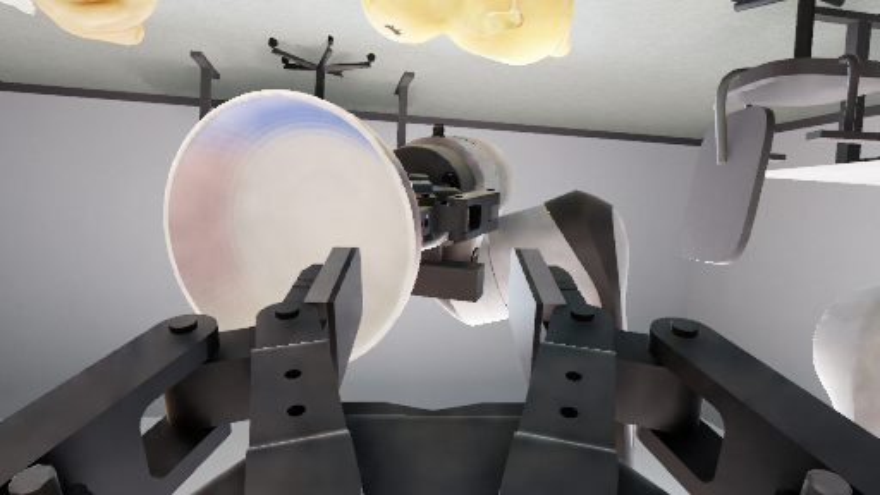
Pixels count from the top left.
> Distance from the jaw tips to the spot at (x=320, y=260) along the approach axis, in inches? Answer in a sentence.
The forward offset of the spot at (x=320, y=260) from the gripper's fingertips along the gripper's axis is 5.0 inches.
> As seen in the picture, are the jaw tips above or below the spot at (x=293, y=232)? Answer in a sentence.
The jaw tips appear below the spot at (x=293, y=232) in the picture.
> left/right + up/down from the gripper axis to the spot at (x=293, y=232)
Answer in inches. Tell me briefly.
You'd move 2.9 inches to the left and 1.2 inches down.
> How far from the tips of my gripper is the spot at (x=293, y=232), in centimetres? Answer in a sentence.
Measured from the fingertips, the spot at (x=293, y=232) is 15.5 centimetres away.
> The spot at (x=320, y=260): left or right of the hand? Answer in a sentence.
In the photo, the spot at (x=320, y=260) is found to the left of the gripper.
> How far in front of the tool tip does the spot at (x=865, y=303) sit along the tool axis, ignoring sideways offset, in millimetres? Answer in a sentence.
In the gripper's forward direction, the gap from the tips to the spot at (x=865, y=303) measures 214 millimetres.
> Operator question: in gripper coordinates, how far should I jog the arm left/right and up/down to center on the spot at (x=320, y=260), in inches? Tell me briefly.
You'd move 2.3 inches to the left and 1.7 inches down.
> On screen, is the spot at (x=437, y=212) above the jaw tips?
Yes.
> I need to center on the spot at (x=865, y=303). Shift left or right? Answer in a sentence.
Aligning the TCP with the spot at (x=865, y=303) requires a shift to the right.
